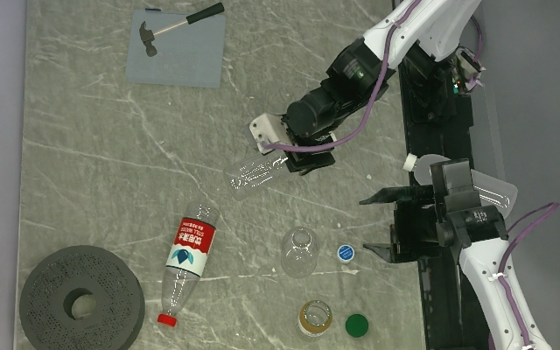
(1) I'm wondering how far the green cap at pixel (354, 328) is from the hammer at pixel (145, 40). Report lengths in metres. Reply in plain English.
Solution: The hammer at pixel (145, 40) and the green cap at pixel (354, 328) are 0.65 metres apart.
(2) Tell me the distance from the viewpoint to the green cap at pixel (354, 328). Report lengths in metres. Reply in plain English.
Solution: The z-distance from the camera to the green cap at pixel (354, 328) is 1.51 metres.
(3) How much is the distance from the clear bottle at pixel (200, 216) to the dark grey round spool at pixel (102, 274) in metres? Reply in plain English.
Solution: The distance from the clear bottle at pixel (200, 216) to the dark grey round spool at pixel (102, 274) is 0.19 metres.
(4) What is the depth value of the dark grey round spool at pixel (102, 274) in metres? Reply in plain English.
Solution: In this image, the depth of the dark grey round spool at pixel (102, 274) is roughly 1.48 metres.
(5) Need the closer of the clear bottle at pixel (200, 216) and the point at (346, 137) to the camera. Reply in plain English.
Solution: Looking at the clear bottle at pixel (200, 216) and the point at (346, 137), what sits nearer the lens is the point at (346, 137).
